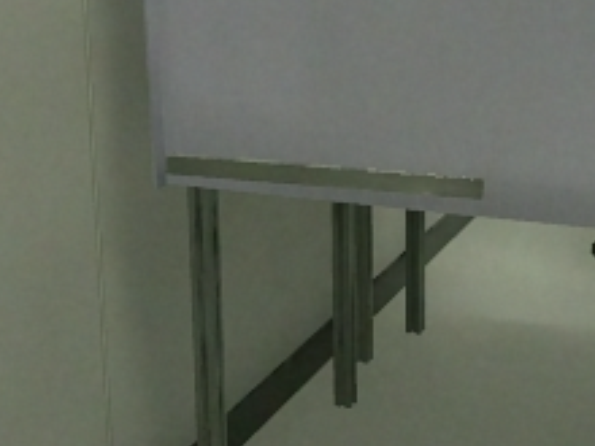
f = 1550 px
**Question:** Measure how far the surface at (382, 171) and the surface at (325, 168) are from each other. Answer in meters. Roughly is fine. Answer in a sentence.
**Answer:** From the surface at (382, 171) to the surface at (325, 168) it is 0.1 m.

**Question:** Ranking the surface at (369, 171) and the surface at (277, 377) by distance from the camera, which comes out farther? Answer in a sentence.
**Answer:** Of the surface at (369, 171) and the surface at (277, 377), the more remote from the camera is the surface at (277, 377).

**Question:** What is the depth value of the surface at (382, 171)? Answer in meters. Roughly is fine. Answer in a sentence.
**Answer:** The surface at (382, 171) has a depth from the camera of 2.4 m.

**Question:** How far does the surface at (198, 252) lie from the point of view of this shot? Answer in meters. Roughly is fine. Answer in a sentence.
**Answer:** The distance from the camera to the surface at (198, 252) comes out to 2.6 m.

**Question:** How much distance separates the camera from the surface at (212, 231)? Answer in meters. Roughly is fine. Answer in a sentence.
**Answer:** Measured from the camera, the surface at (212, 231) is 2.6 m away.

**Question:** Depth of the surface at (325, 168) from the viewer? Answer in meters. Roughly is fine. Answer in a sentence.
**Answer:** In this image, the depth of the surface at (325, 168) is roughly 2.4 m.

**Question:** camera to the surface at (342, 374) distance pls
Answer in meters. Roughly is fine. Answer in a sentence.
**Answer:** Measured from the camera, the surface at (342, 374) is 3.4 m away.

